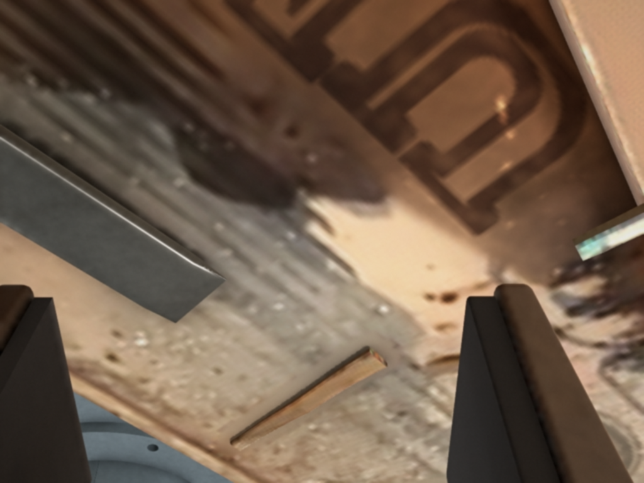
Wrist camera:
Quick one: the surface at column 126, row 127 nearer the lens than the wooden splinter at column 359, row 365?
Yes
please estimate depth for the surface at column 584, row 59
No need to be exact.
14cm
What's the camera depth reading for the surface at column 110, row 472? No need to be exact.
59cm
What depth does the camera see the surface at column 443, row 217 at? No need to be exact.
18cm
Now find how far the wooden splinter at column 359, row 365 is from the surface at column 492, row 269. No need to be exact.
4cm
